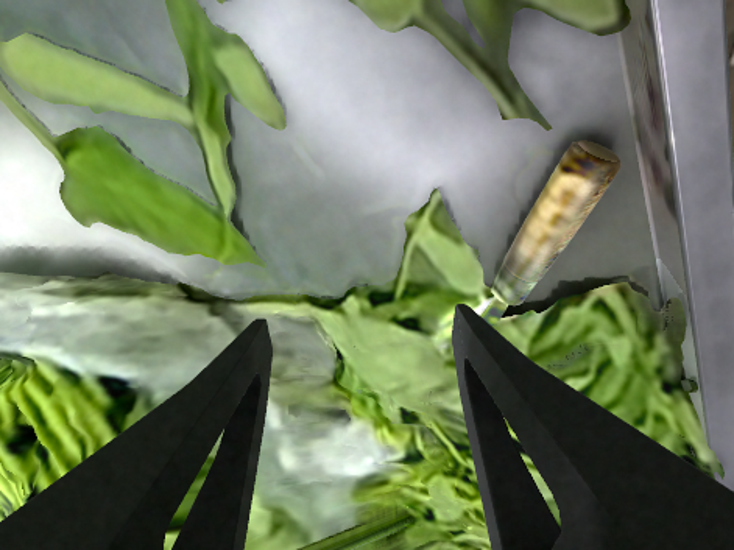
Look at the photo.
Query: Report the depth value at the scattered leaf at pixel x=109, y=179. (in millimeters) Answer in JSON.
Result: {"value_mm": 261}
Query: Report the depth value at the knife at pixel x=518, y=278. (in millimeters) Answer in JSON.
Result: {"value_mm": 236}
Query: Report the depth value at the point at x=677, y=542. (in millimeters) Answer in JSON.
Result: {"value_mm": 46}
